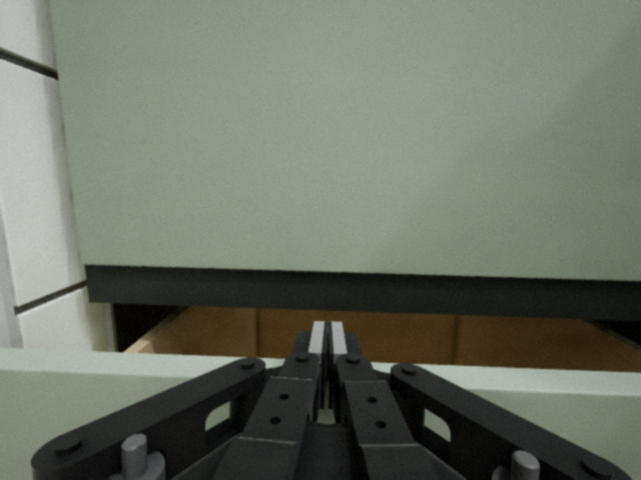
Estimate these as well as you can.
The 3D distance between the point at (459, 456) and the point at (632, 221) comes to eight inches.
By my estimate, the point at (621, 314) is eight inches from the camera.
The camera is separated from the point at (632, 221) by eight inches.
Out of the point at (617, 292) and the point at (459, 456), the one further from the camera is the point at (617, 292).
